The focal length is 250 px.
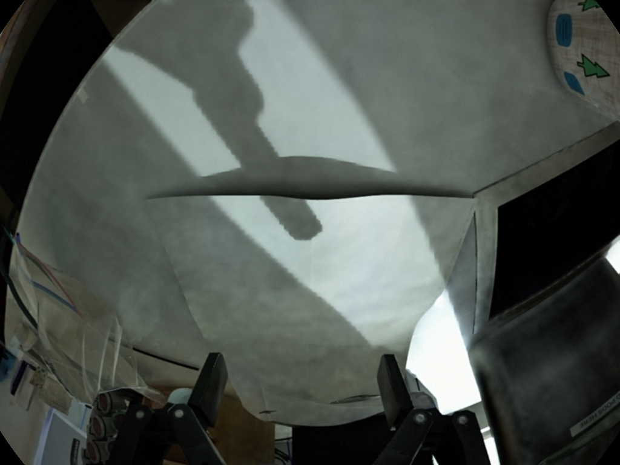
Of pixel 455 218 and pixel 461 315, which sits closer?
pixel 455 218

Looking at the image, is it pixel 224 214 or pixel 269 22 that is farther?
pixel 224 214

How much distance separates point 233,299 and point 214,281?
20 millimetres

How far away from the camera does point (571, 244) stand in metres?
0.186

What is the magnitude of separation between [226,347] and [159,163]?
169 mm

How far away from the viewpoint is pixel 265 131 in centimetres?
9.7

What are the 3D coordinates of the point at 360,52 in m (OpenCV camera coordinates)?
(0.019, -0.068, 0.078)

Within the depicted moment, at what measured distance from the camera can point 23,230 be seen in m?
0.121

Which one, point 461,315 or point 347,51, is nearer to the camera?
point 347,51

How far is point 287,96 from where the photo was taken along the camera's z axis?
89 mm

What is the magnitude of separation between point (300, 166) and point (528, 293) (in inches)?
10.49

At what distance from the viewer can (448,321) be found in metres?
0.194

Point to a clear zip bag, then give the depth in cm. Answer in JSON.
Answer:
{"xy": [63, 324], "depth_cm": 9.6}

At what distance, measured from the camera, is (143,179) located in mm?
107

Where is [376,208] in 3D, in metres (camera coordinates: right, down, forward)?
(0.031, -0.011, 0.113)

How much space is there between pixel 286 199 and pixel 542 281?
282 millimetres

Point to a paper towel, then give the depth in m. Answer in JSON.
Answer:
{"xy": [303, 306], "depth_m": 0.166}

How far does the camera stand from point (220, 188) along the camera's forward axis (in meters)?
0.112

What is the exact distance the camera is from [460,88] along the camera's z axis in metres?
0.084
